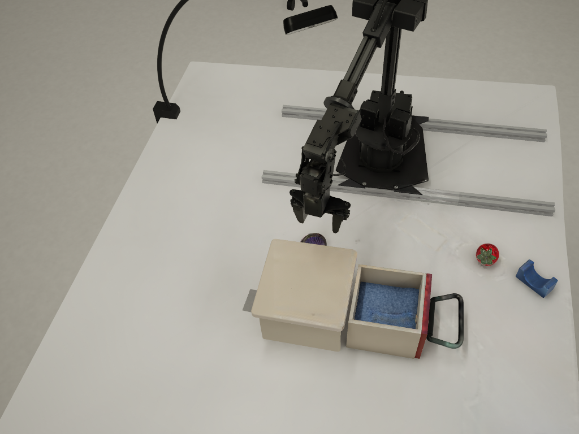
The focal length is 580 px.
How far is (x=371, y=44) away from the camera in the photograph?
34.81 inches

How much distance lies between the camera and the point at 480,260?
1056 millimetres

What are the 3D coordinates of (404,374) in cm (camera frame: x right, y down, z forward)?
(18.7, 25.6, 95.1)

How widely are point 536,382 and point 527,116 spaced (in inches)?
25.21

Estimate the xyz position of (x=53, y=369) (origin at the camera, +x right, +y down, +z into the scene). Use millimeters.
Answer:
(-397, 258, 985)

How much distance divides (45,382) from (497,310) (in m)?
0.78

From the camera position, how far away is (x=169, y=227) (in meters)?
1.16

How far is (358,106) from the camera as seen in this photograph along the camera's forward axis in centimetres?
136.3

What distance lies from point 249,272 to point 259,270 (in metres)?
0.02

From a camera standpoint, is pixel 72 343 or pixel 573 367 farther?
pixel 72 343

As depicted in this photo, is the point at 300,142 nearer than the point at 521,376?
No

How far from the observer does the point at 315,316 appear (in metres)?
0.91

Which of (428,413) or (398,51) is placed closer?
(428,413)

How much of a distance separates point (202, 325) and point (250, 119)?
1.749ft

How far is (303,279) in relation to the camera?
3.116 ft

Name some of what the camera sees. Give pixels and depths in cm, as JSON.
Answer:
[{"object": "blue block", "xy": [541, 289], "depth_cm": 101.6}, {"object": "beige drawer box", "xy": [309, 308], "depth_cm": 91.5}, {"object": "red strawberry", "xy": [489, 251], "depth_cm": 104.5}]

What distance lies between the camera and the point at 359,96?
4.541 ft

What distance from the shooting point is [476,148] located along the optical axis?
1.26m
